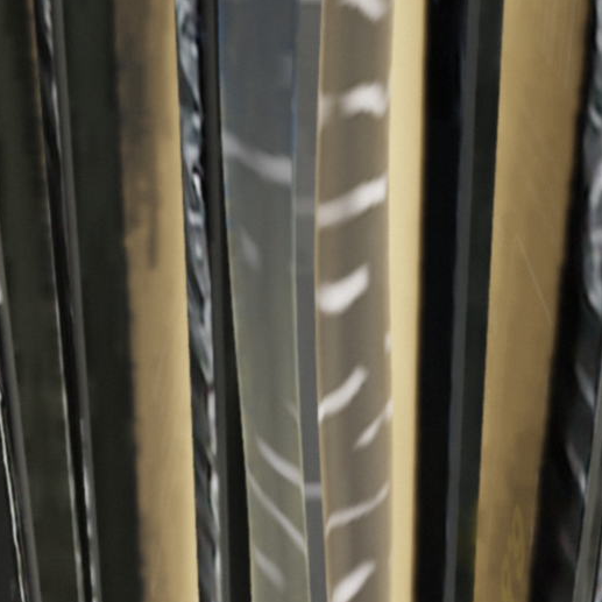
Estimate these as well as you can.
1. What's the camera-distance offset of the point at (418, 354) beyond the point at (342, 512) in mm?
Depth difference is 63 mm.
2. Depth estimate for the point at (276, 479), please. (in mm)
The point at (276, 479) sits about 80 mm away.
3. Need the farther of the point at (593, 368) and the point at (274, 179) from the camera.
Probably the point at (593, 368).
